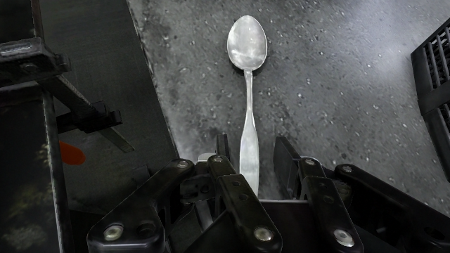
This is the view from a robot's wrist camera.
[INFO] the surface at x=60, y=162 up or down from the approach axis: down
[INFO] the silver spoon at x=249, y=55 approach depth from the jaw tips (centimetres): 7.5
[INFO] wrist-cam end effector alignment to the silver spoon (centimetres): right by 0.9 and up by 6.2
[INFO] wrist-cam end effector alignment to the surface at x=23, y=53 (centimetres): left by 15.3 and up by 6.7
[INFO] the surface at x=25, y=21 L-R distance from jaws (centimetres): left by 20.6
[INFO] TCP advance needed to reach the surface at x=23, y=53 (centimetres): 1.0
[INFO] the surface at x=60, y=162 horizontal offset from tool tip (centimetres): left by 14.8
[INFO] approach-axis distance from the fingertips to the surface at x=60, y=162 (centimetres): 0.8
